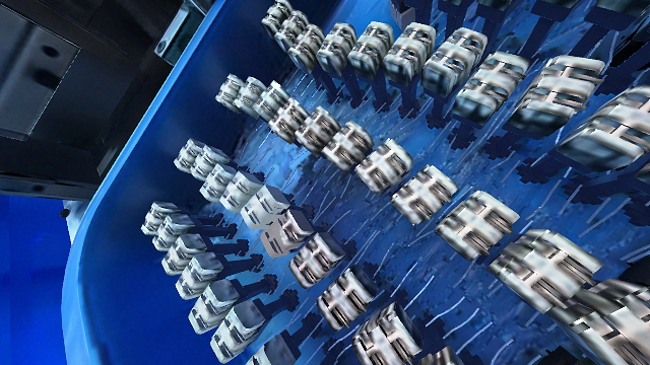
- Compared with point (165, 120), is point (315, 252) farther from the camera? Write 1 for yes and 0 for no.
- 0
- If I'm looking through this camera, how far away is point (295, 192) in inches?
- 5.4 inches.
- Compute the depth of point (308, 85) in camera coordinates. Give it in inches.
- 5.8 inches.
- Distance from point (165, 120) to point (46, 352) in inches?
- 7.6 inches.
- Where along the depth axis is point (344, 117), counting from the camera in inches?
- 5.1 inches.
